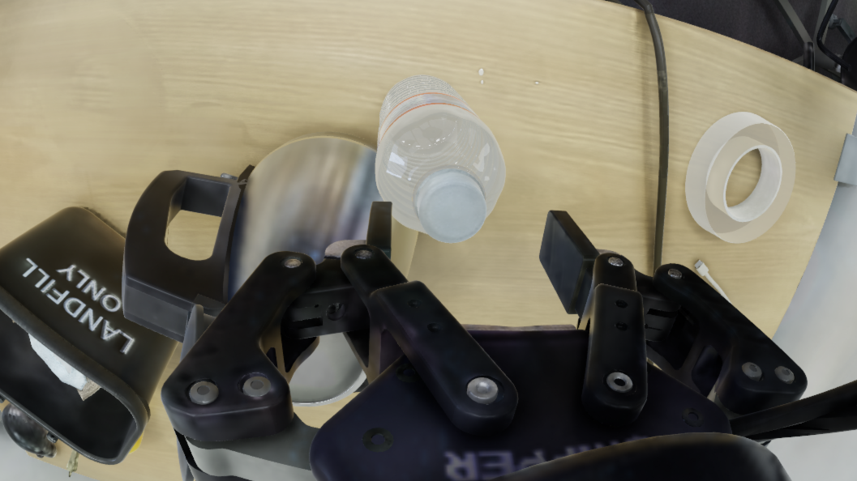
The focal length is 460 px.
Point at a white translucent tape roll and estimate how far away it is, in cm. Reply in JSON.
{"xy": [741, 131], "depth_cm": 32.7}
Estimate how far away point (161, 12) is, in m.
0.313
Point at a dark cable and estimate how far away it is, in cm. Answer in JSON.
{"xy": [662, 185], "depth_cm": 35.5}
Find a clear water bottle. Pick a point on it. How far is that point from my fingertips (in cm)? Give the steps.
Where the fingertips would meet: at (467, 224), depth ≈ 17.2 cm
Clear water bottle: at (414, 134), depth ≈ 20.1 cm
Forward = object depth − fingertip depth = 20.1 − 17.2 = 2.9 cm
Right of the fingertips ≈ -1.8 cm
Down from the fingertips ≈ -3.9 cm
Total distance = √(forward² + right² + down²) = √(2.9² + (-1.8)² + (-3.9)²) = 5.2 cm
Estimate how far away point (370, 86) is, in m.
0.344
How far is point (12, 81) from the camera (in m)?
0.325
